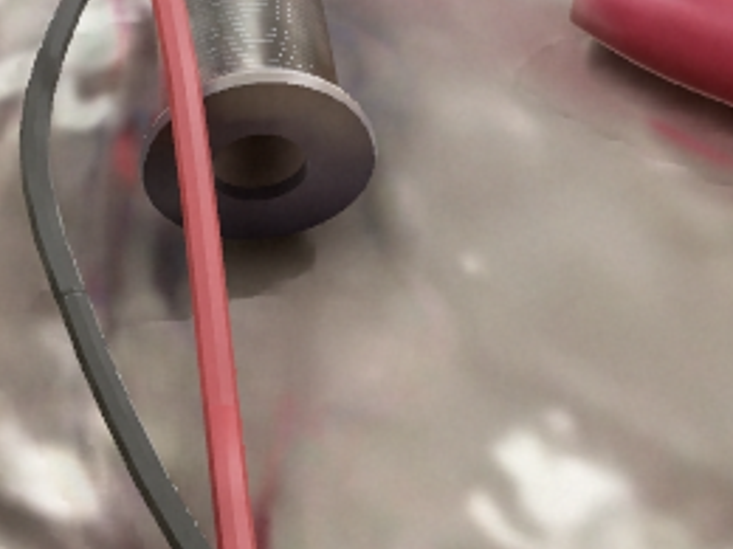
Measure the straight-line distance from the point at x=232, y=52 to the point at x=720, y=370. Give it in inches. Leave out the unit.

2.7

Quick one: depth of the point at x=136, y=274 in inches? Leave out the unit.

7.9

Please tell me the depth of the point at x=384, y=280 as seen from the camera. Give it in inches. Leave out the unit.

7.9

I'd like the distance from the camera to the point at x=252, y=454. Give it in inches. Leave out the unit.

7.2

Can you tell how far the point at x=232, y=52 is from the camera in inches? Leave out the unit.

7.6

